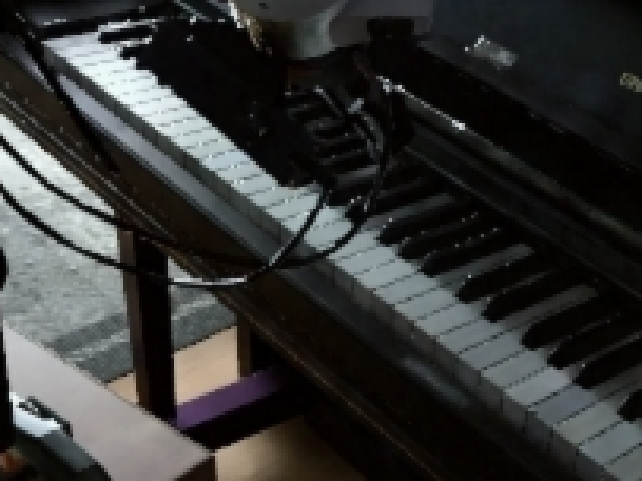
Prompt: what is distance of pixel (x=226, y=194) to the camera
Response: Around 104.2 centimetres.

Prompt: Depth-wise, pixel (x=112, y=378) or pixel (x=545, y=374): which comes first?
Response: Pixel (x=545, y=374).

Prompt: pixel (x=49, y=314) further than 100 centimetres from cam
Answer yes or no.
Response: Yes.

Prompt: i need the depth for pixel (x=83, y=378)
Response: Around 83.0 centimetres.

Prompt: Estimate the distance between the camera and pixel (x=166, y=390).
Response: Around 168.2 centimetres.

Prompt: Could you estimate how far pixel (x=283, y=134) is from the camera?
Response: Around 78.8 centimetres.

Prompt: Any idea how far pixel (x=283, y=134) is from pixel (x=49, y=314)?
Response: Around 141.3 centimetres.

